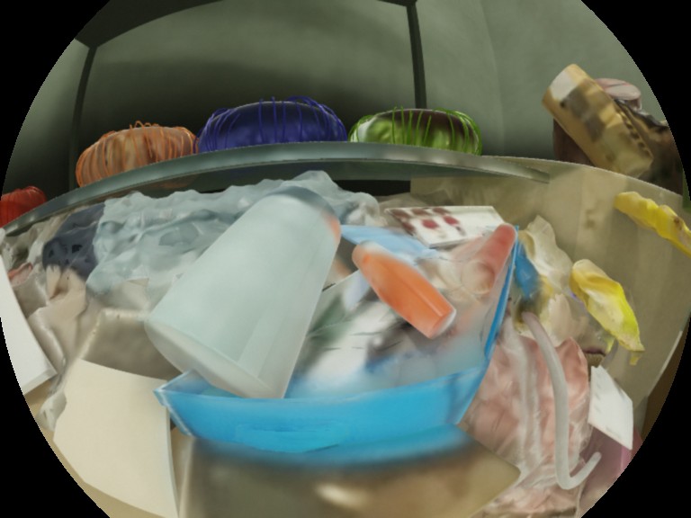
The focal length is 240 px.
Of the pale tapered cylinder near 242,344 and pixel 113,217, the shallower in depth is the pale tapered cylinder near 242,344.
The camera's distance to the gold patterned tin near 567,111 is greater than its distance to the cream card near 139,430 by 0.09 m.
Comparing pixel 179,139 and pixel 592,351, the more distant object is pixel 179,139.
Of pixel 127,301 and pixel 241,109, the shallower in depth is pixel 127,301.
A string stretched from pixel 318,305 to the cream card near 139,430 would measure 0.07 m.
